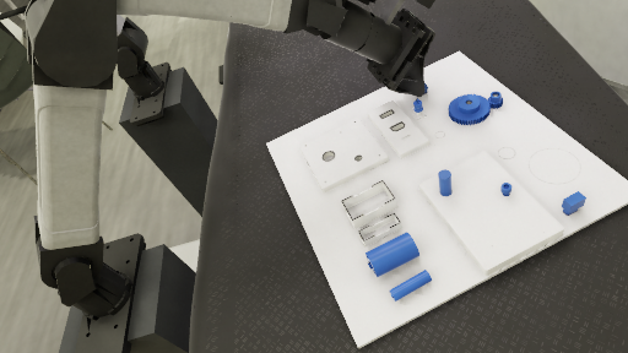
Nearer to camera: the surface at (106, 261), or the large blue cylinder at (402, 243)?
Comparing the surface at (106, 261) and the large blue cylinder at (402, 243), the smaller distance from the camera belongs to the large blue cylinder at (402, 243).

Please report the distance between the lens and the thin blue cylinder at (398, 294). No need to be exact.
The z-distance from the camera to the thin blue cylinder at (398, 294) is 46 cm.

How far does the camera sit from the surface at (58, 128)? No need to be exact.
The camera sees the surface at (58, 128) at a depth of 42 cm.

